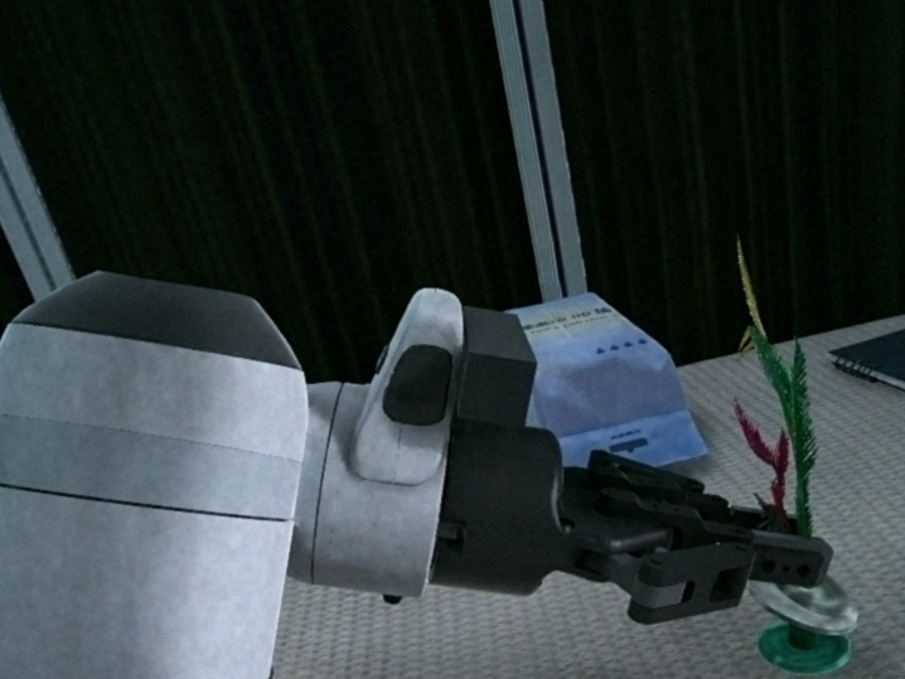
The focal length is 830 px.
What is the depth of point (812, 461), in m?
0.340
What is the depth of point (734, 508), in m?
0.385
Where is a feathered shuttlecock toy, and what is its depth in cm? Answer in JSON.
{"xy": [803, 615], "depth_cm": 36.4}
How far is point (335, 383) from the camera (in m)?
0.351
